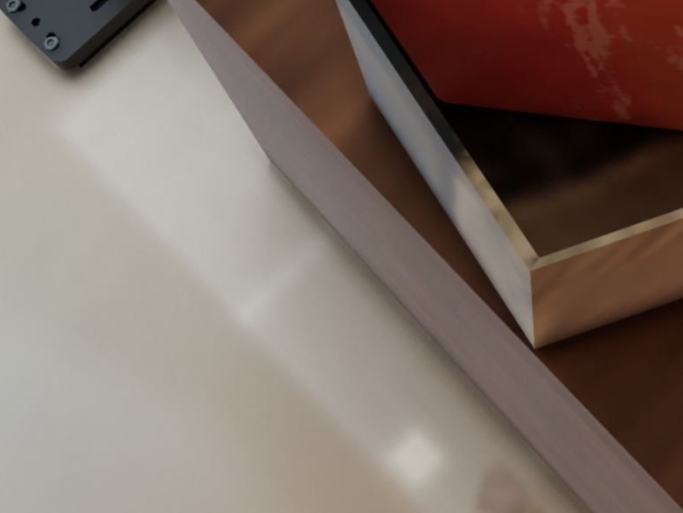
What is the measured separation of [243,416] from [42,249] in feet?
0.506

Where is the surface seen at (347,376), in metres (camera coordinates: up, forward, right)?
(-0.061, 0.515, 0.003)

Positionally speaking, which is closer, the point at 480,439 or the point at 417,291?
the point at 417,291

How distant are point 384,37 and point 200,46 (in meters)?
0.213

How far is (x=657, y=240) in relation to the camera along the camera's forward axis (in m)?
0.217

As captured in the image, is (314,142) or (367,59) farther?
(314,142)

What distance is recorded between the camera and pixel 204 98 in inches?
22.88

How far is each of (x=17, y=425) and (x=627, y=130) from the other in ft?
1.247

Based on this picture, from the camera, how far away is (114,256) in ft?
1.840

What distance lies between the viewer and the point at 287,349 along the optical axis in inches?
20.70

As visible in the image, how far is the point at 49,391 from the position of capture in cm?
54.4

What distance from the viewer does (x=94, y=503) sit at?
1.708ft

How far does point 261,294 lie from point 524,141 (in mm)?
268

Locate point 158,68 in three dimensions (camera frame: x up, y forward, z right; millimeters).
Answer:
(110, 593, -107)

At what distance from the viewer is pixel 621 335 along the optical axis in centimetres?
27.7

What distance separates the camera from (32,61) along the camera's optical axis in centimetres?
61.1

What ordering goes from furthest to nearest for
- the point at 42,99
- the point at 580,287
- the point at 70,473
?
1. the point at 42,99
2. the point at 70,473
3. the point at 580,287

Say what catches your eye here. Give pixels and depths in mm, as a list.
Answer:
- thin red panel [593, 46]: 250 mm
